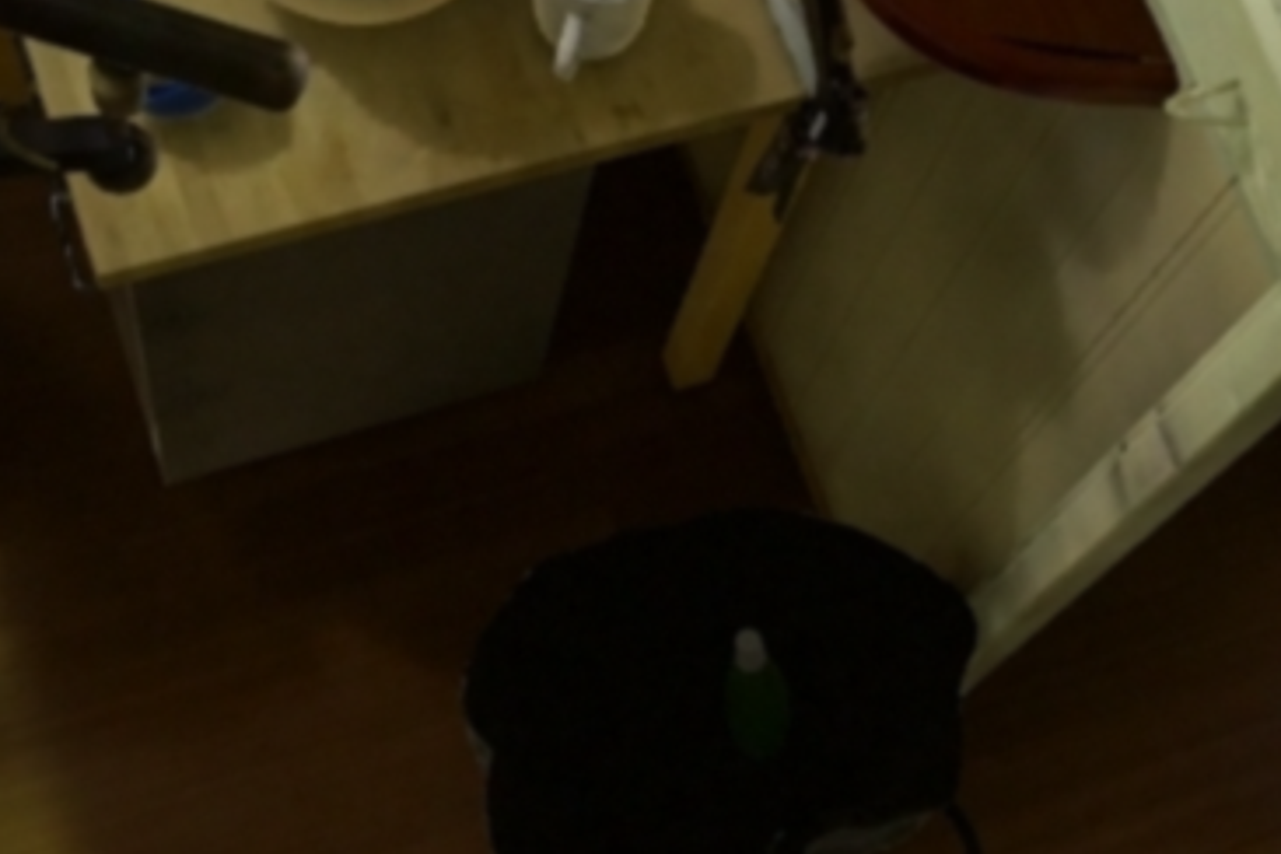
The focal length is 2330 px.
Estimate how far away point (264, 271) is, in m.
1.949
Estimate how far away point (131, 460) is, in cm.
246.4
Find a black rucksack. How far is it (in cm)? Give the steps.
Pixel: (691, 726)
Opposite edges: (483, 805), (962, 709)
Size in the image = sqrt((962 - 483)^2 + (805 - 709)^2) = 489 px
Physical size ≈ 45.2 cm
Distance = focal length * physical size / size in the image = 2330 * 45.2 / 489 = 215.4 cm
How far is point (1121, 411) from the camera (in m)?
1.804
